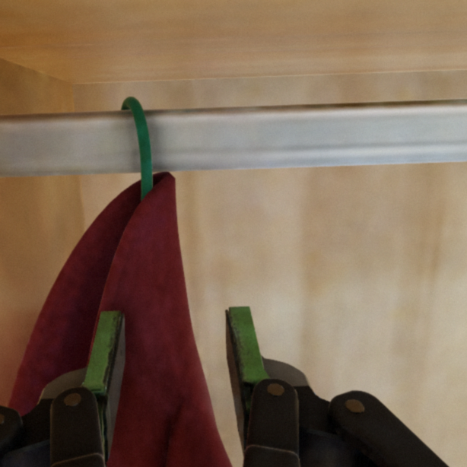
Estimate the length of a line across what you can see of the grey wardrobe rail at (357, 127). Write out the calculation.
Actual span ≈ 2.9 cm
Edge pixels: (357, 101), (359, 164)
Span in pixels = sqrt((359 - 357)^2 + (164 - 101)^2) = 63 px
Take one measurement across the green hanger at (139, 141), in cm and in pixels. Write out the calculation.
Actual span ≈ 4.4 cm
Edge pixels: (129, 96), (150, 190)
Span in pixels = sqrt((150 - 129)^2 + (190 - 96)^2) = 96 px
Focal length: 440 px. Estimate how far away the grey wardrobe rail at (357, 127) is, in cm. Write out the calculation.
Depth = focal length * actual span / span in pixels = 440 * 2.9 / 63 = 20.3 cm
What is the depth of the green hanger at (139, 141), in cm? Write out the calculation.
Depth = focal length * actual span / span in pixels = 440 * 4.4 / 96 = 20.2 cm
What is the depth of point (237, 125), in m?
0.202
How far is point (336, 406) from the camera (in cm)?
10.9
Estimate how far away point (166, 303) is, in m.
0.185
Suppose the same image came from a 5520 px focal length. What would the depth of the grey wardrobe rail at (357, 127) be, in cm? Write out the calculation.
Depth = focal length * actual span / span in pixels = 5520 * 2.9 / 63 = 254.1 cm
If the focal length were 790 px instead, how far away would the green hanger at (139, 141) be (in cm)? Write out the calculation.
Depth = focal length * actual span / span in pixels = 790 * 4.4 / 96 = 36.2 cm
